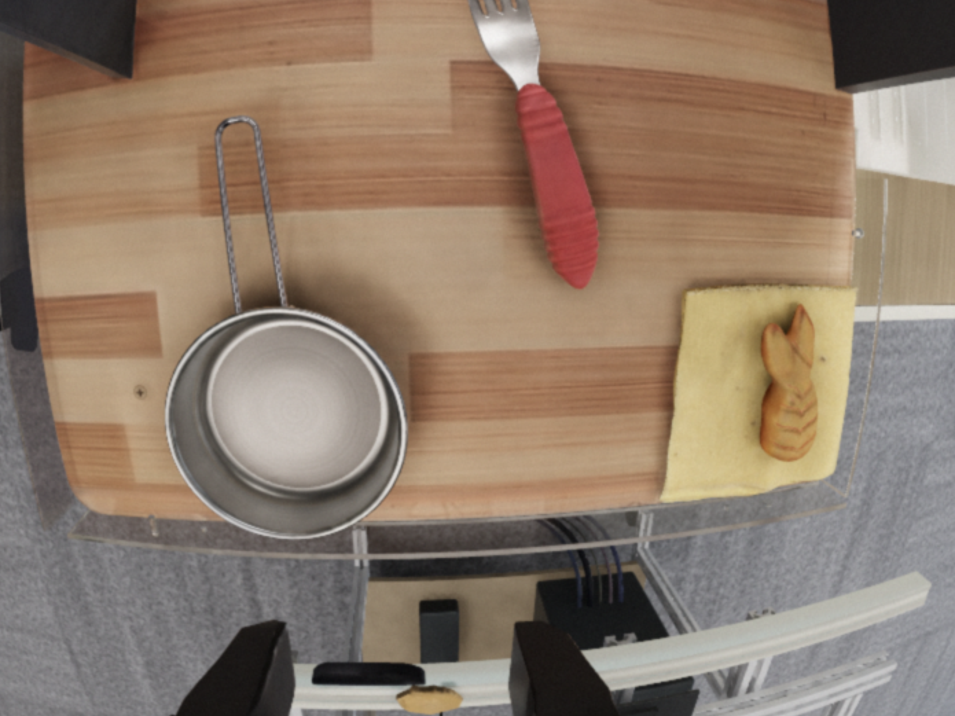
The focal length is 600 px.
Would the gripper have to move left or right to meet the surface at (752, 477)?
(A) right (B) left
(A)

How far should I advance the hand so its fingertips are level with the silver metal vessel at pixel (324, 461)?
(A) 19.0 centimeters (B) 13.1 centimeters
(B)

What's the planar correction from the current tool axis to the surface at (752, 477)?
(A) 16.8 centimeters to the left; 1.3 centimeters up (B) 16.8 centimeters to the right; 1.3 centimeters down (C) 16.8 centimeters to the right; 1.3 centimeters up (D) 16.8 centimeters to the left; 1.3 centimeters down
(B)

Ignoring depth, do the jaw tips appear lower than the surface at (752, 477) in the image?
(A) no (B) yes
(B)

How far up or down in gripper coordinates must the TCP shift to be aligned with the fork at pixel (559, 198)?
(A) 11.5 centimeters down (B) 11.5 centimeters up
(B)

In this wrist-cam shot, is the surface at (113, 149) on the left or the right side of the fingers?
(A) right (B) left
(B)

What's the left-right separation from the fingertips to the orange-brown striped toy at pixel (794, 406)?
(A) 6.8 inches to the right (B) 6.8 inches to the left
(A)

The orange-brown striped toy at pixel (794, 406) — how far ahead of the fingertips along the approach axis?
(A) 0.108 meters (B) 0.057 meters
(A)

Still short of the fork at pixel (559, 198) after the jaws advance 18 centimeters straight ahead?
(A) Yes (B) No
(B)

